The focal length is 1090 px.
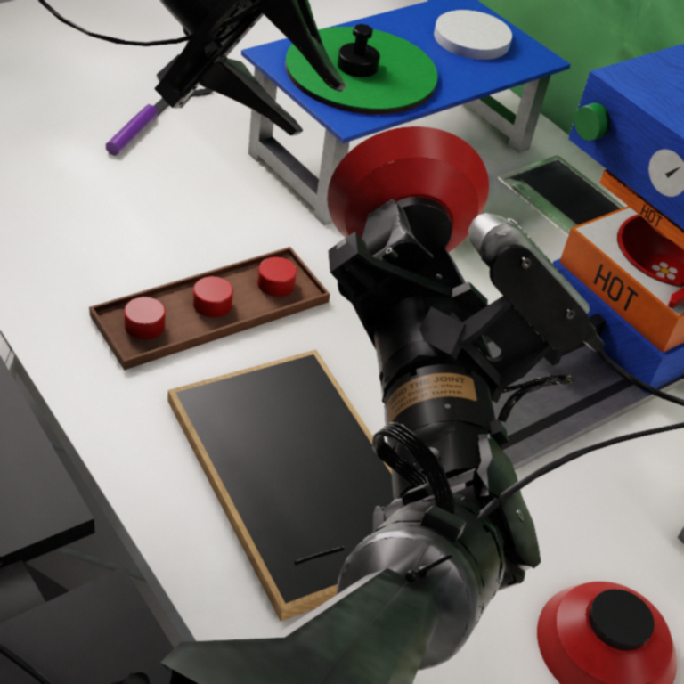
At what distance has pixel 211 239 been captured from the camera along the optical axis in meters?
1.09

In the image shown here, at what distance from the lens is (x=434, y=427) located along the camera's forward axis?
0.54 meters

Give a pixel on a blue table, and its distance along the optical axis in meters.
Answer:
(508,59), 1.174 meters

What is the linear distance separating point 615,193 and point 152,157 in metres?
0.50

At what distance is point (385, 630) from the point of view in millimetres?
366

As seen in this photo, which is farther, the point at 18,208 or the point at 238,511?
the point at 18,208

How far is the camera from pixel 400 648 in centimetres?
35.7

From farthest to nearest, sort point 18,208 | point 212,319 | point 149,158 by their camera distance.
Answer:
point 149,158 > point 18,208 > point 212,319

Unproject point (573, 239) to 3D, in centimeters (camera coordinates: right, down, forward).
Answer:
(21.3, -9.5, 101.1)

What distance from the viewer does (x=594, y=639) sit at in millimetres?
780

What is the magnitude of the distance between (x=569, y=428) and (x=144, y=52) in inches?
28.06

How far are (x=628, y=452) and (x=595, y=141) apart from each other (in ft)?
0.90

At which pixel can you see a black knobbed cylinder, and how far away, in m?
(359, 61), 1.089 m

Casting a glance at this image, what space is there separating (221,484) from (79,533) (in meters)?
0.11

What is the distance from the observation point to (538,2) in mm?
1294

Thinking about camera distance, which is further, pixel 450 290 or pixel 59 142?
pixel 59 142

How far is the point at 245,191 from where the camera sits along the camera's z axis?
45.31 inches

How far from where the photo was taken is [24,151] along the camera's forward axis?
1153mm

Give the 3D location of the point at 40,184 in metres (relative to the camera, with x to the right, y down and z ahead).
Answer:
(-0.308, -0.161, 1.118)

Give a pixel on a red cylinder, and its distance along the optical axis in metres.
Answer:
(210, 295), 0.994 metres
